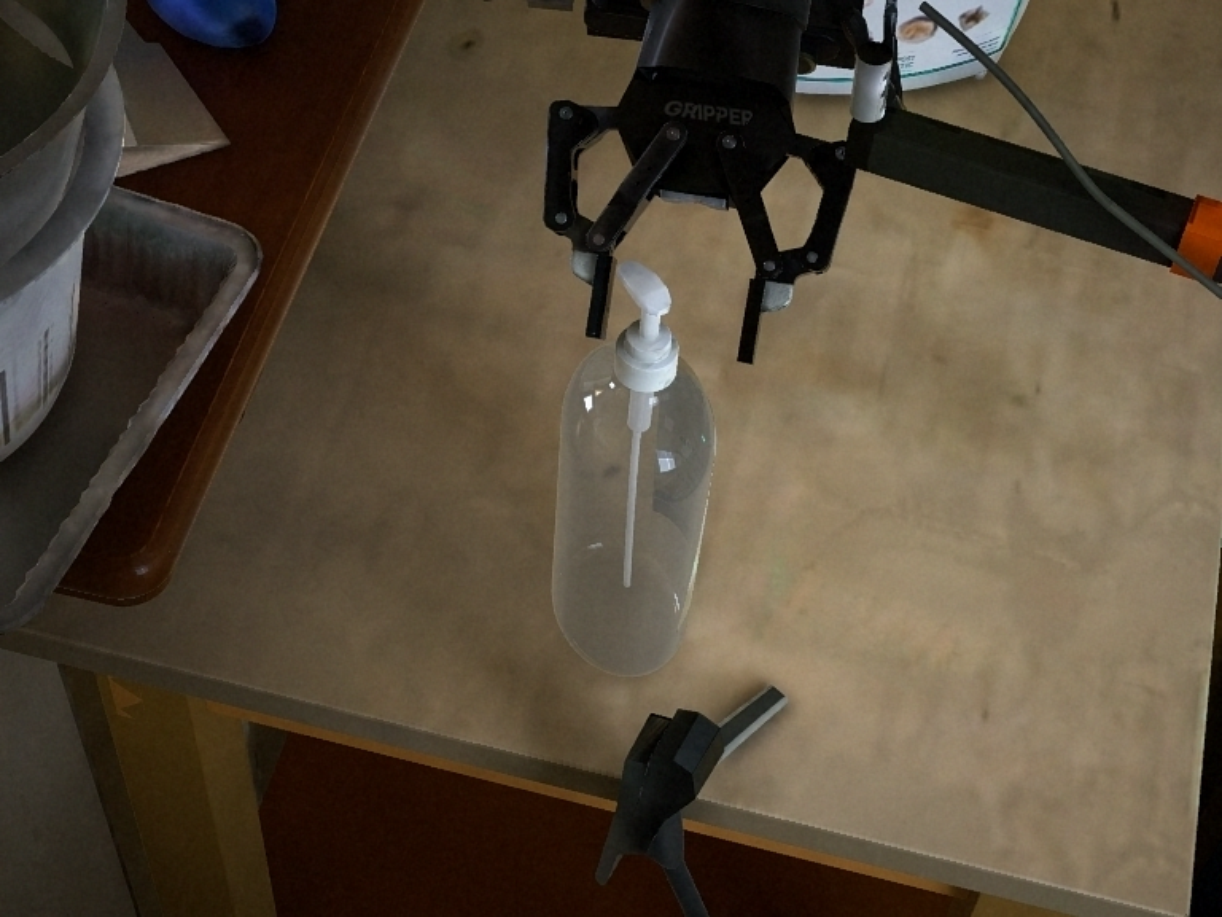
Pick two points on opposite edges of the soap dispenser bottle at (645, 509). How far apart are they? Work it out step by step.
Real size ≈ 7.7 cm
Opposite edges: (557, 504), (706, 513)
Size in the image = √((706 - 557)² + (513 - 504)²) = 149 px
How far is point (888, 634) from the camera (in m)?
1.13
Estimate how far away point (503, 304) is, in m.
1.26
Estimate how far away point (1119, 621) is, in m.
1.14
